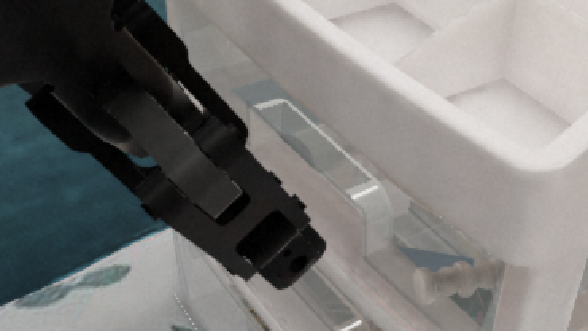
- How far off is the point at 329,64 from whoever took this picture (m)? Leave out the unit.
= 0.272
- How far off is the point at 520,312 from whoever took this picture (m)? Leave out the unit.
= 0.242
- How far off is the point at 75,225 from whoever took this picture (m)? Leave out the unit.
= 0.529
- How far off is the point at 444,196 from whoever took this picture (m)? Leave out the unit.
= 0.244
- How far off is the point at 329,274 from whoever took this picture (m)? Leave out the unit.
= 0.319
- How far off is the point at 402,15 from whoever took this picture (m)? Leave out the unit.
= 0.326
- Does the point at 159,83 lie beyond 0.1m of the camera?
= Yes.
